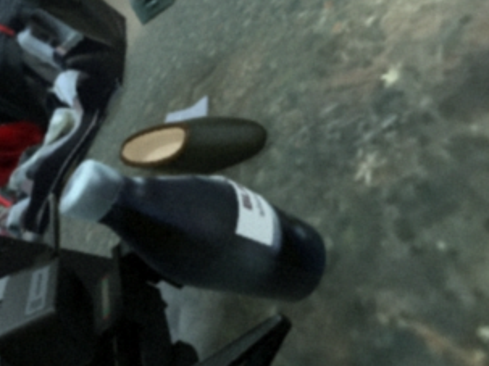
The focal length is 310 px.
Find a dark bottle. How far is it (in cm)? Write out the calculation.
Location: (234, 257)
Edge pixels: (191, 286), (242, 185)
Size in the image = sqrt((242 - 191)**2 + (286 - 185)**2) = 113 px
Physical size ~ 6.6 cm
Distance = focal length * physical size / size in the image = 310 * 6.6 / 113 = 18.1 cm
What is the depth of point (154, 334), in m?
0.208
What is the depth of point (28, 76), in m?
0.794
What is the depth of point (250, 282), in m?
0.196
